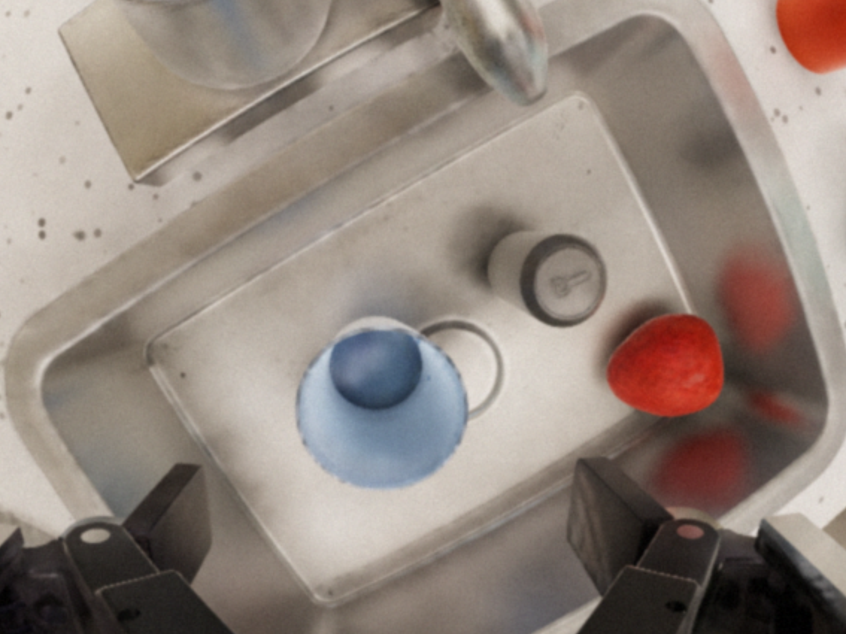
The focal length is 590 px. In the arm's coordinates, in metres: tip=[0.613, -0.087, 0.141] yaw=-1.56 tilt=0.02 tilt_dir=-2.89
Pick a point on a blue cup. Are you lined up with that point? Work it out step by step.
Blue cup: pixel (378, 369)
Where the gripper would land: (381, 397)
Error right in the picture: about -0.001 m
Error up in the picture: about 0.012 m
Picture right, in the arm's axes = (cos(yaw), sin(yaw)) = (cos(-1.56), sin(-1.56)) = (0.011, -1.000)
Picture up, in the arm's axes = (-sin(yaw), cos(yaw)) = (1.000, 0.011)
Move = error right * picture right + error up * picture up = -0.001 * (0.011, -1.000) + 0.012 * (1.000, 0.011) = (0.012, 0.001) m
New position = tip + move = (0.613, -0.087) + (0.012, 0.001) = (0.625, -0.086) m
Length of the move = sqrt(0.012^2 + 0.001^2) = 0.012 m
Lined up (within 0.02 m)? 0.012 < 0.02, so yes
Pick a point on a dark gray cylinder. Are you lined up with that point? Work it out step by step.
Dark gray cylinder: pixel (564, 293)
Where the gripper would land: (381, 397)
Error right in the picture: about 0.053 m
Error up in the picture: about 0.046 m
Picture right, in the arm's axes = (cos(yaw), sin(yaw)) = (cos(-1.56), sin(-1.56)) = (0.011, -1.000)
Picture up, in the arm's axes = (-sin(yaw), cos(yaw)) = (1.000, 0.011)
Move = error right * picture right + error up * picture up = 0.053 * (0.011, -1.000) + 0.046 * (1.000, 0.011) = (0.047, -0.052) m
New position = tip + move = (0.613, -0.087) + (0.047, -0.052) = (0.660, -0.139) m
Length of the move = sqrt(0.047^2 + (-0.052)^2) = 0.070 m
Lined up (within 0.02 m)? 0.070 >= 0.02, so no
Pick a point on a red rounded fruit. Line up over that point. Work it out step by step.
Red rounded fruit: pixel (652, 381)
Where the gripper would land: (381, 397)
Error right in the picture: about 0.097 m
Error up in the picture: about 0.012 m
Picture right, in the arm's axes = (cos(yaw), sin(yaw)) = (cos(-1.56), sin(-1.56)) = (0.011, -1.000)
Picture up, in the arm's axes = (-sin(yaw), cos(yaw)) = (1.000, 0.011)
Move = error right * picture right + error up * picture up = 0.097 * (0.011, -1.000) + 0.012 * (1.000, 0.011) = (0.013, -0.097) m
New position = tip + move = (0.613, -0.087) + (0.013, -0.097) = (0.626, -0.184) m
Length of the move = sqrt(0.013^2 + (-0.097)^2) = 0.098 m
Lined up already (within 0.02 m)? 0.098 >= 0.02, so no
